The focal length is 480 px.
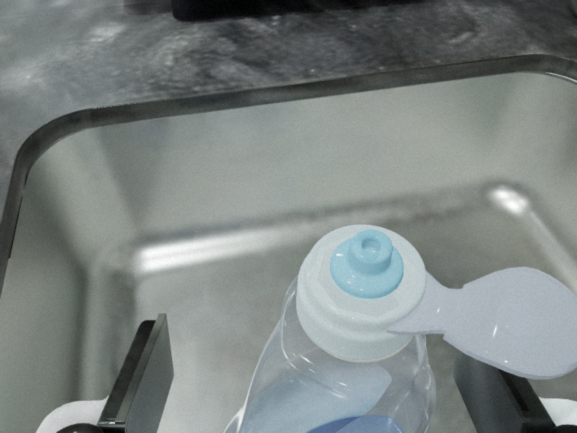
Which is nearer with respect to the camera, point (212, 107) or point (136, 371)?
point (136, 371)

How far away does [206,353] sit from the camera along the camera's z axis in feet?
1.141

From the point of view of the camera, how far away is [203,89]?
1.065 ft

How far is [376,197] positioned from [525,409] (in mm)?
335

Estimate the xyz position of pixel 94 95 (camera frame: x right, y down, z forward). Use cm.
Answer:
(-12.9, -8.0, 31.9)

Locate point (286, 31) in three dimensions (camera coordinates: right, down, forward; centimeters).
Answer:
(-0.2, -14.8, 38.2)

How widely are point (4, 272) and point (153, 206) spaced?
0.153 metres

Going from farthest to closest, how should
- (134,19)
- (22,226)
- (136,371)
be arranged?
(134,19)
(22,226)
(136,371)

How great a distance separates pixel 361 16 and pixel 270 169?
0.150 meters

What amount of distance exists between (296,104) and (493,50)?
0.511ft

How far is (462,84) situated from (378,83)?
74 millimetres

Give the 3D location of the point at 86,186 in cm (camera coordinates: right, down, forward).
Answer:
(-14.5, -2.2, 34.5)

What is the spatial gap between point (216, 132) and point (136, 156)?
0.199 feet

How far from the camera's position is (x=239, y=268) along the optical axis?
0.398 m

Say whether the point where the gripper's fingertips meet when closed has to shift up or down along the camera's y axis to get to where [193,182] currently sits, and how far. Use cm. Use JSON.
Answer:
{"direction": "up", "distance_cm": 5.9}

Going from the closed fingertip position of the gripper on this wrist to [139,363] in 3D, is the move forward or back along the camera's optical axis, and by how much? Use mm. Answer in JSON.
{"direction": "back", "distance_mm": 33}

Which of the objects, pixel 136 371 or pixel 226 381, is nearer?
pixel 136 371

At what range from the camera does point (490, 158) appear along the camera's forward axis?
430 mm

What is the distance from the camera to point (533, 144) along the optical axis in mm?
410

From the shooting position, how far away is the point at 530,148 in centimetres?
41.3

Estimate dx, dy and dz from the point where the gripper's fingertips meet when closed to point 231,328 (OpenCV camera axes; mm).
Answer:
(-50, 52, 216)

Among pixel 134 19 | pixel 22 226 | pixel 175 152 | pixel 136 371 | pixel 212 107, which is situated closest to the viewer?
pixel 136 371

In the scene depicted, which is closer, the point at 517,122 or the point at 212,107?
the point at 212,107

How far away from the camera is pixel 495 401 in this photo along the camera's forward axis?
11.1 cm

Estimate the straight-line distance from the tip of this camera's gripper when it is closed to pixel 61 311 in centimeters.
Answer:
21.7

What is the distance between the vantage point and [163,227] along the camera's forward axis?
15.65 inches

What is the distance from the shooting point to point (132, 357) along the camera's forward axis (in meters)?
0.116
